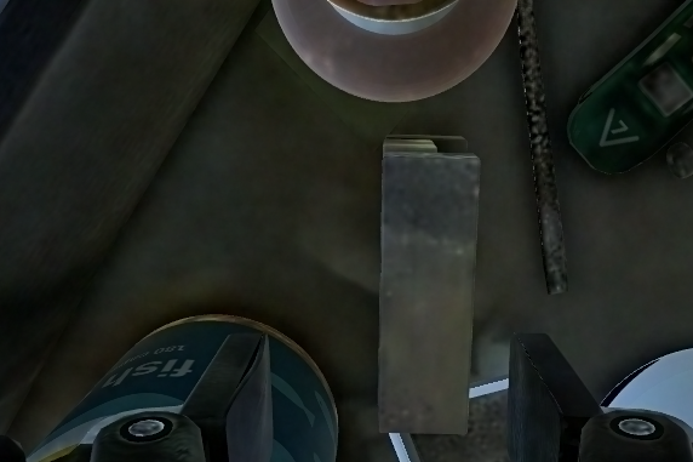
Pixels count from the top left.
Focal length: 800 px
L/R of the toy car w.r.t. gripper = right
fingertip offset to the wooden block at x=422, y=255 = 0.9 centimeters right / 0.7 centimeters up / 7.1 centimeters forward
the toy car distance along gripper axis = 11.1 centimeters
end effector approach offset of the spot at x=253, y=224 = 12.5 centimeters
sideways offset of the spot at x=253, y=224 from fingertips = 4.3 centimeters left
